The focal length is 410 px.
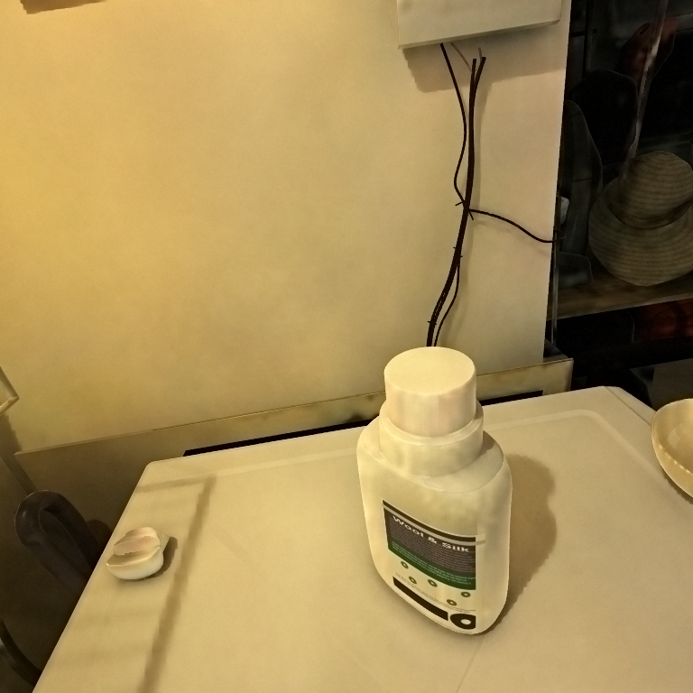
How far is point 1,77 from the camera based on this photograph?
47.1 cm

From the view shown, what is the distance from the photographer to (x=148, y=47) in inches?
18.37

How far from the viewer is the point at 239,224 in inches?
22.09

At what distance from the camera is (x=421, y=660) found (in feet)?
1.060

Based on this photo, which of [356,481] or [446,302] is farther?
[446,302]

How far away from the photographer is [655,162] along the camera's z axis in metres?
0.954

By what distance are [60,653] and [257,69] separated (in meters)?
0.630

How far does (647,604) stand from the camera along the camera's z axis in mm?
334

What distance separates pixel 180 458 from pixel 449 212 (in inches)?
20.20

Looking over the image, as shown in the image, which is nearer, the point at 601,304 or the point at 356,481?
the point at 356,481

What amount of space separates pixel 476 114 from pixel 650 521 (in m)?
0.496

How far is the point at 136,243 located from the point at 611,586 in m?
0.653

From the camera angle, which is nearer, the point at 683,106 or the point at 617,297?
the point at 617,297

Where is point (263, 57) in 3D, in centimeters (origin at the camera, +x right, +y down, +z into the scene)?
(-9.6, -33.7, 47.9)

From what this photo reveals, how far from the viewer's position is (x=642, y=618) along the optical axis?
1.069 feet

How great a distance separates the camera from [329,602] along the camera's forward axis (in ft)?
1.229

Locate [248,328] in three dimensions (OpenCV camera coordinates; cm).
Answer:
(-15.0, -2.8, 63.1)
